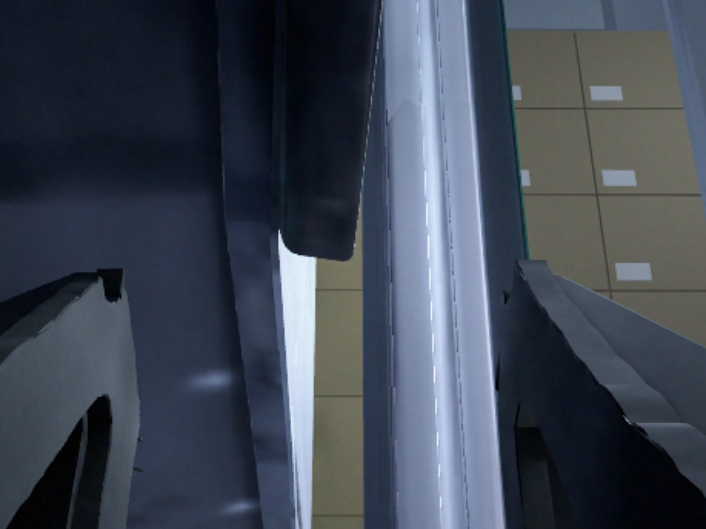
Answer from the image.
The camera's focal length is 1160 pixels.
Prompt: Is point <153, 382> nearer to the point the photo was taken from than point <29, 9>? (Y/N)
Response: N

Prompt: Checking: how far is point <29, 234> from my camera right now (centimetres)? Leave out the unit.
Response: 12.4

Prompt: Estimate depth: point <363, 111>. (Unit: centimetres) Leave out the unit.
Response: 9.2

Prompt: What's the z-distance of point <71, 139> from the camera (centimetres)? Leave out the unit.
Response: 10.9

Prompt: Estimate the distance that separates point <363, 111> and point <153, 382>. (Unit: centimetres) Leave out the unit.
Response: 7.5

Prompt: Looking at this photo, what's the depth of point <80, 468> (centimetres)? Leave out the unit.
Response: 9.2

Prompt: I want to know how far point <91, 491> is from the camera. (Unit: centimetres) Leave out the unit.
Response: 9.1

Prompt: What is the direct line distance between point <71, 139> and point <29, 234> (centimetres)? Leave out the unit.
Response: 1.9

